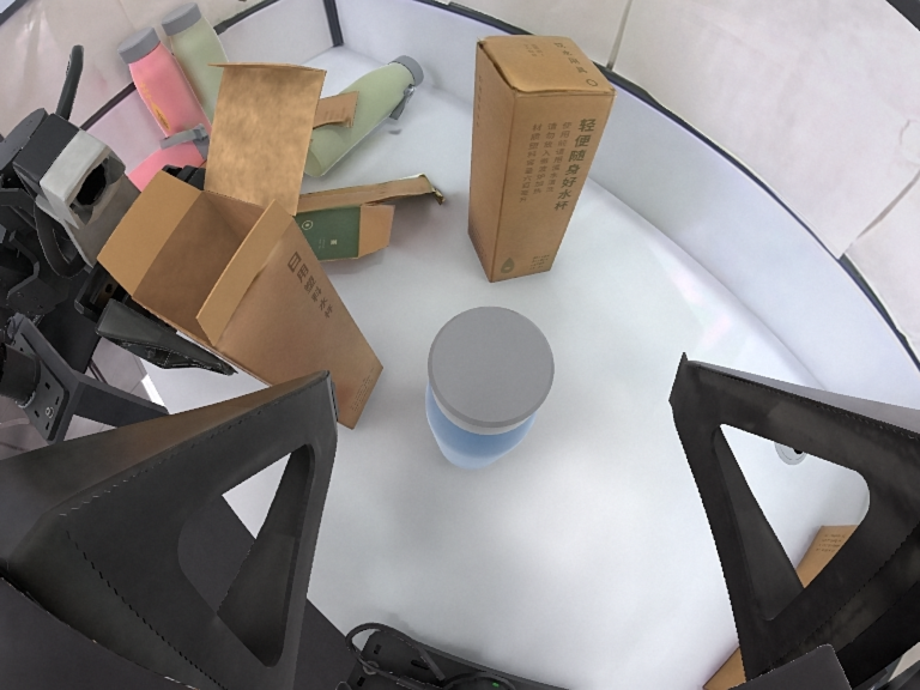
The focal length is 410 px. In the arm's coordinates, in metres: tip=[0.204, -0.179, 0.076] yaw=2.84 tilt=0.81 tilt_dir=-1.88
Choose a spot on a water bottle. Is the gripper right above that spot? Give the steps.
Water bottle: pixel (500, 345)
Where the gripper would land: (496, 421)
Error right in the image ≈ 0.002 m
Error up in the image ≈ 0.027 m
Image right, in the arm's axes = (cos(yaw), sin(yaw)) = (cos(2.84), sin(2.84)) = (-0.955, 0.297)
Image up, in the arm's axes = (-sin(yaw), cos(yaw)) = (-0.297, -0.955)
Move = error right × image right + error up × image up = 0.002 × (-0.955, 0.297) + 0.027 × (-0.297, -0.955) = (-0.010, -0.025) m
Goal = tip + move = (0.204, -0.179) + (-0.010, -0.025) = (0.194, -0.204) m
Length of the move = √((-0.010)² + (-0.025)²) = 0.027 m
Lined up (within 0.02 m)? 0.027 ≥ 0.02, so no
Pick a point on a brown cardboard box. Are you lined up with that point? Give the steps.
Brown cardboard box: pixel (204, 270)
Where the gripper would land: (496, 421)
Error right in the image ≈ -0.141 m
Error up in the image ≈ 0.075 m
Image right, in the arm's axes = (cos(yaw), sin(yaw)) = (cos(2.84), sin(2.84)) = (-0.955, 0.297)
Image up, in the arm's axes = (-sin(yaw), cos(yaw)) = (-0.297, -0.955)
Move = error right × image right + error up × image up = -0.141 × (-0.955, 0.297) + 0.075 × (-0.297, -0.955) = (0.112, -0.114) m
Goal = tip + move = (0.204, -0.179) + (0.112, -0.114) = (0.316, -0.293) m
Length of the move = √(0.112² + (-0.114)²) = 0.160 m
Lined up (within 0.02 m)? 0.160 ≥ 0.02, so no
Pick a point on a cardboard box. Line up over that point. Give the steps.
Cardboard box: pixel (368, 228)
Where the gripper would land: (496, 421)
Error right in the image ≈ -0.093 m
Error up in the image ≈ 0.197 m
Image right, in the arm's axes = (cos(yaw), sin(yaw)) = (cos(2.84), sin(2.84)) = (-0.955, 0.297)
Image up, in the arm's axes = (-sin(yaw), cos(yaw)) = (-0.297, -0.955)
Move = error right × image right + error up × image up = -0.093 × (-0.955, 0.297) + 0.197 × (-0.297, -0.955) = (0.030, -0.216) m
Goal = tip + move = (0.204, -0.179) + (0.030, -0.216) = (0.234, -0.395) m
Length of the move = √(0.030² + (-0.216)²) = 0.218 m
Lined up already (within 0.02 m)? 0.218 ≥ 0.02, so no
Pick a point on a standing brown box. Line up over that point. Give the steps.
Standing brown box: pixel (561, 100)
Where the gripper would land: (496, 421)
Error right in the image ≈ 0.041 m
Error up in the image ≈ 0.164 m
Image right, in the arm's axes = (cos(yaw), sin(yaw)) = (cos(2.84), sin(2.84)) = (-0.955, 0.297)
Image up, in the arm's axes = (-sin(yaw), cos(yaw)) = (-0.297, -0.955)
Move = error right × image right + error up × image up = 0.041 × (-0.955, 0.297) + 0.164 × (-0.297, -0.955) = (-0.088, -0.144) m
Goal = tip + move = (0.204, -0.179) + (-0.088, -0.144) = (0.116, -0.323) m
Length of the move = √((-0.088)² + (-0.144)²) = 0.169 m
Lined up already (within 0.02 m)? 0.169 ≥ 0.02, so no
